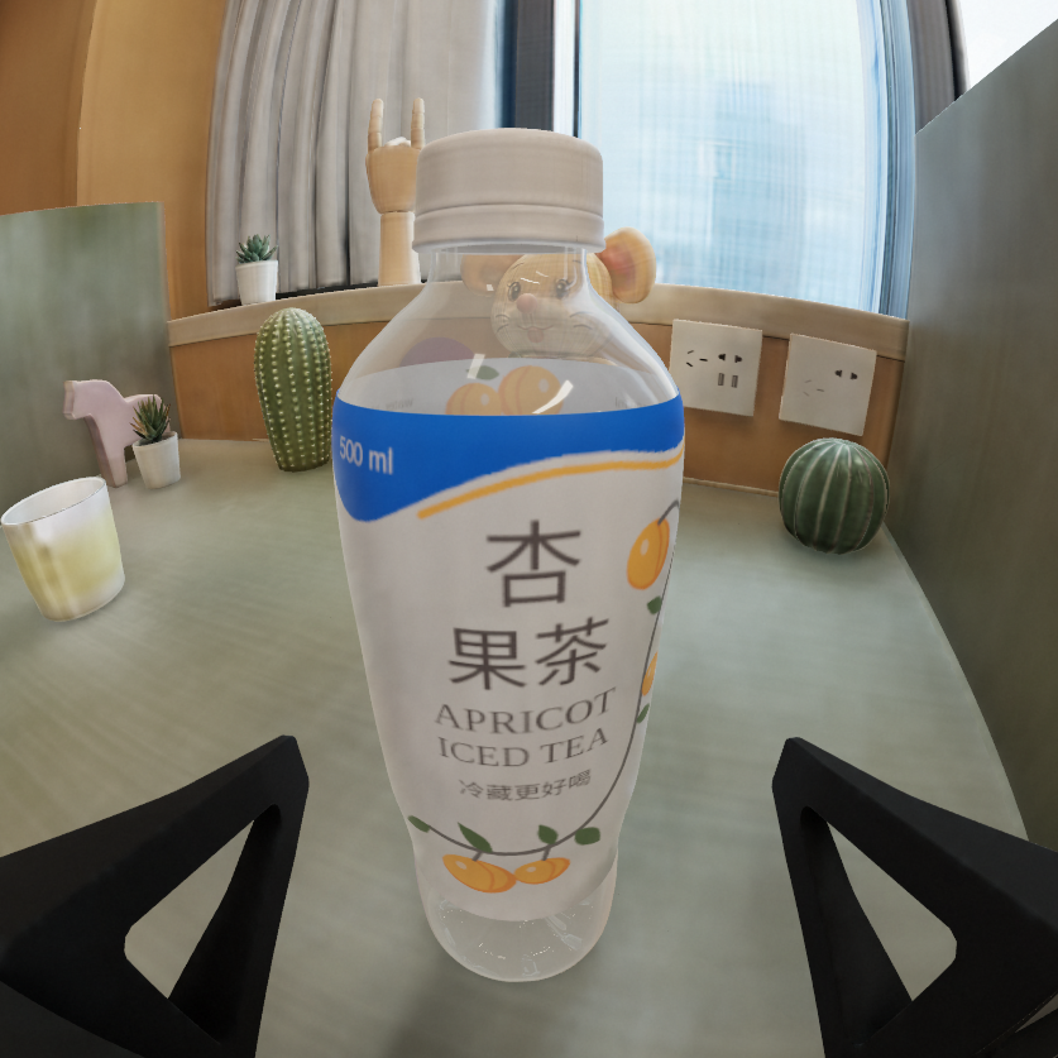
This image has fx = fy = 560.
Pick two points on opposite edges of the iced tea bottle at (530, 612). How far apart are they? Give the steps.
True size ~ 5.2 cm
Edge pixels: (354, 612), (664, 612)
Size in the image = 664 - 354 = 310 px
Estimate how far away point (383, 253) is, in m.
0.638
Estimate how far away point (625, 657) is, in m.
0.091
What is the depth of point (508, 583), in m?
0.075
